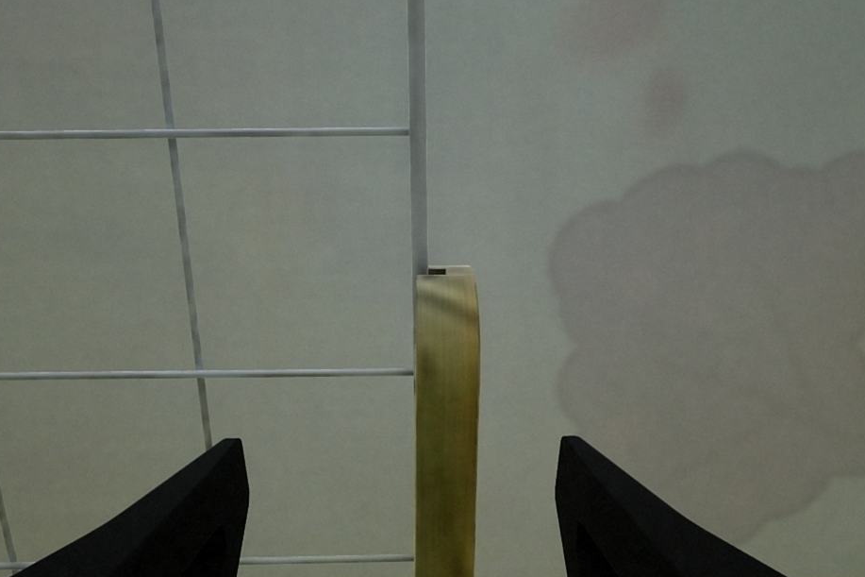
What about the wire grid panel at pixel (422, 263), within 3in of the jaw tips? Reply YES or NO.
YES
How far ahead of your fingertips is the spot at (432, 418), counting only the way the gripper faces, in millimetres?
The approach-axis offset between the TCP and the spot at (432, 418) is 8mm.
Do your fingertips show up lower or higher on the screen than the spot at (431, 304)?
The fingertips are lower in the image.
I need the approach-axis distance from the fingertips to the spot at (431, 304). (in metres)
The approach-axis offset between the TCP and the spot at (431, 304) is 0.02m.
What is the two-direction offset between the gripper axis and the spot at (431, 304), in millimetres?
Aligning the claw with the spot at (431, 304) in the gripper's own frame takes 6mm to the right and 22mm up.
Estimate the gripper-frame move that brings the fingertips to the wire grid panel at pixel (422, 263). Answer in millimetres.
In the gripper's frame, the offset from the fingertips to the wire grid panel at pixel (422, 263) is 4mm to the right, 24mm up and 33mm forward.
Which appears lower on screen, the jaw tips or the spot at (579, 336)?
In the photo, the jaw tips appear lower than the spot at (579, 336).
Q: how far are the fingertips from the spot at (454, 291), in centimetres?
Measured from the fingertips, the spot at (454, 291) is 3cm away.
